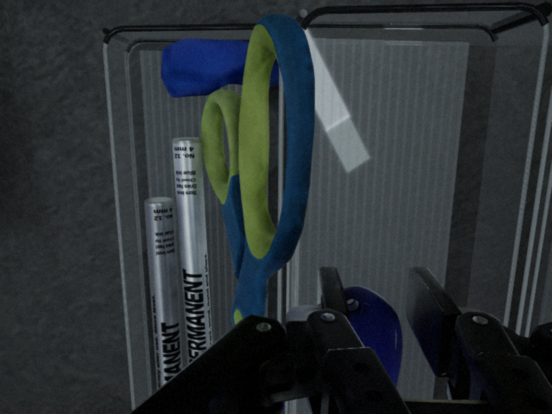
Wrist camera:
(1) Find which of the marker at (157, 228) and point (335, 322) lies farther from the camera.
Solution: marker at (157, 228)
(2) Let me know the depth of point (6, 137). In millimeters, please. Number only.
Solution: 209
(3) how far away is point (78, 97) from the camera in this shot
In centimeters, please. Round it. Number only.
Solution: 20
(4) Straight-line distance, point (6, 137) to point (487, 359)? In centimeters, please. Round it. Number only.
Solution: 22
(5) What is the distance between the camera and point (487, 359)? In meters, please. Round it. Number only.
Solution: 0.10
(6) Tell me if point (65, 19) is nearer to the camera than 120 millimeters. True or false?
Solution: false
